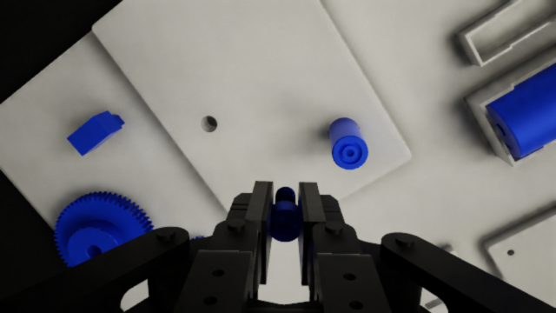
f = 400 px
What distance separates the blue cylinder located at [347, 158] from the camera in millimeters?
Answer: 182
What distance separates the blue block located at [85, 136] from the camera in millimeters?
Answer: 215
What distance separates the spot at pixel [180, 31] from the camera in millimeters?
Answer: 206
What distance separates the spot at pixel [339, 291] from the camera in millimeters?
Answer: 77
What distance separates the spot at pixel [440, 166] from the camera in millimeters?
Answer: 230
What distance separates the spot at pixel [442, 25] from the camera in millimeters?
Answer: 208
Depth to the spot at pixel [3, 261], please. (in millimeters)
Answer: 284
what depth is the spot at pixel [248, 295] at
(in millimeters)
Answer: 90
